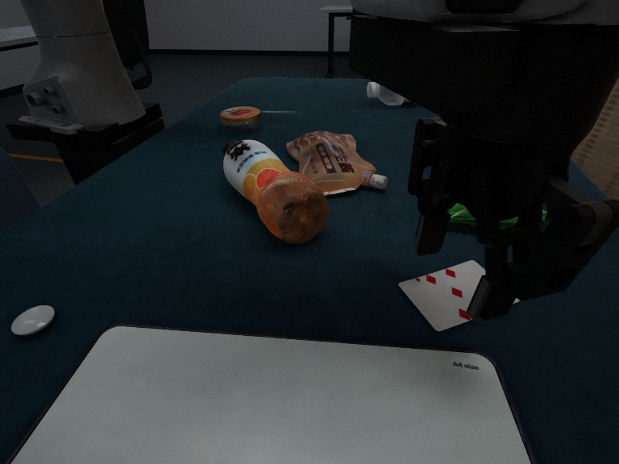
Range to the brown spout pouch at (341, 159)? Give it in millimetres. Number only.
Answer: 460
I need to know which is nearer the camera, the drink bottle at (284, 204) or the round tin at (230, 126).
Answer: drink bottle
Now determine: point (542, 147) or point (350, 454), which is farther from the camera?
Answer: point (350, 454)
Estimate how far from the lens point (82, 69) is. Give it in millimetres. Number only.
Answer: 544
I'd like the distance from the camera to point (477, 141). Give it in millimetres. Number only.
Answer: 191
